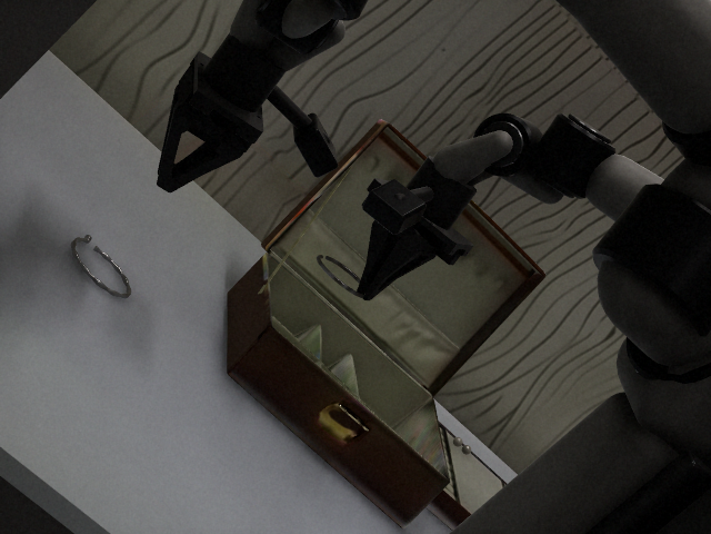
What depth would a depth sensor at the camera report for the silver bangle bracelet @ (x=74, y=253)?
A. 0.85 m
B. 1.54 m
B
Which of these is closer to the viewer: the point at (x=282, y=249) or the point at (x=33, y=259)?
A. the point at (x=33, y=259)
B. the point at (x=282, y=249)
A
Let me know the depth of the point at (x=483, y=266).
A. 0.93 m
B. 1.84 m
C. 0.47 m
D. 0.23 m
B
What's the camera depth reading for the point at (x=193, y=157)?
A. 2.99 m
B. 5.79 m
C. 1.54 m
C
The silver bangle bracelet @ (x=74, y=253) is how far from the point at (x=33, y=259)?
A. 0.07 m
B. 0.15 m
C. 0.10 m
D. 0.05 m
A
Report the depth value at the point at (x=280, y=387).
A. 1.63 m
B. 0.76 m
A
